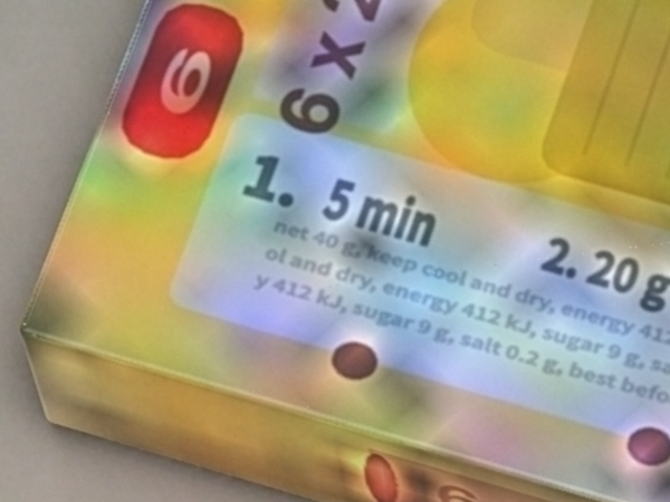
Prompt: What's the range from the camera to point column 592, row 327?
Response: Around 22.9 inches

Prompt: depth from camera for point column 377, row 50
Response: Around 23.5 inches

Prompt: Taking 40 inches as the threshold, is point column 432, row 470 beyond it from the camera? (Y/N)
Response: N

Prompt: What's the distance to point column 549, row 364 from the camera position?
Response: Around 22.9 inches

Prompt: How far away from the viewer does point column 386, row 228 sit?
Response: Around 23.2 inches

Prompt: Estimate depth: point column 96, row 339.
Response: Around 23.0 inches

